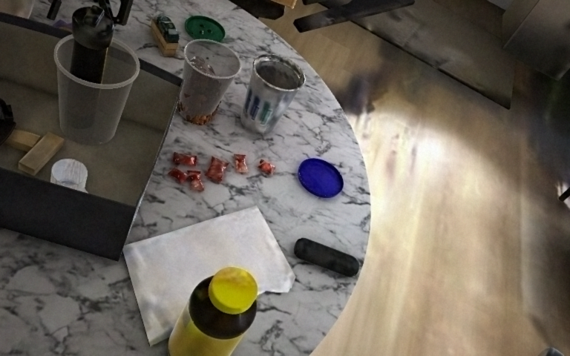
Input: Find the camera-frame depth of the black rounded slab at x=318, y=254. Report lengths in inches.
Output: Approximately 35.0 inches.
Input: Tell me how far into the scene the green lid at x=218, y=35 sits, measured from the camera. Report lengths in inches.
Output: Approximately 47.3 inches.
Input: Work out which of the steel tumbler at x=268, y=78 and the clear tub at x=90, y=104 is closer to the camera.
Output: The clear tub.
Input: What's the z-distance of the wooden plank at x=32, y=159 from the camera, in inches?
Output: Approximately 32.1 inches.
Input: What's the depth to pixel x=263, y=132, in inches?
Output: Approximately 41.0 inches.
